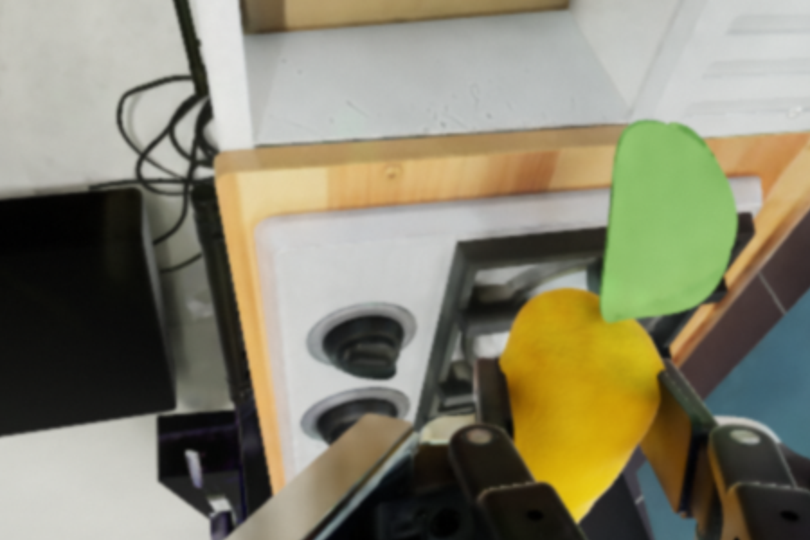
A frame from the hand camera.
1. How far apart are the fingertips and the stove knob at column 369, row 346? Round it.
5 inches
